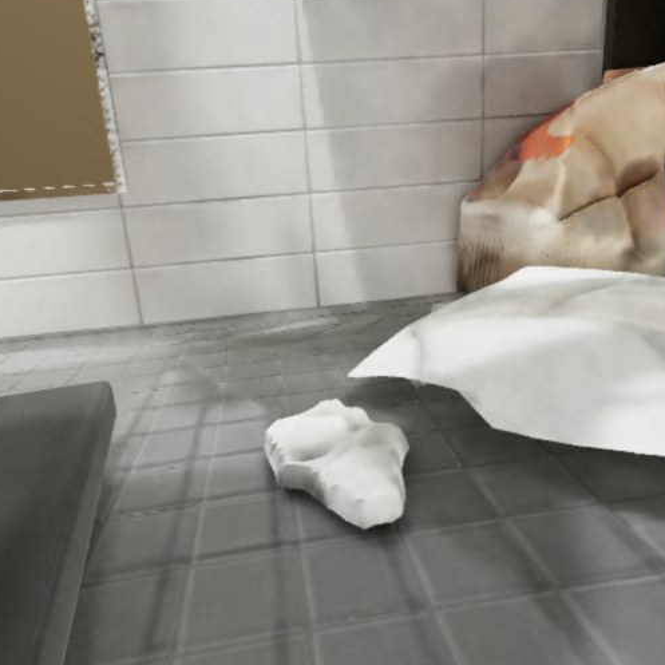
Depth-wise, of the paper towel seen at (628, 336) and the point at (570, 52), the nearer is the paper towel seen at (628, 336).
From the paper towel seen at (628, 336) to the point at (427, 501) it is 17.1 cm.
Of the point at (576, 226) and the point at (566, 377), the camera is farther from the point at (576, 226).
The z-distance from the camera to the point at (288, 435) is 32.9 cm.
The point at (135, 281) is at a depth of 70.5 cm.
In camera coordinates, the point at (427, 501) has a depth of 28.5 cm.
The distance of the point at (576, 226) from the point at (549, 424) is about 36.2 cm.
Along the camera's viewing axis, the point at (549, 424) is 28.8 cm out.
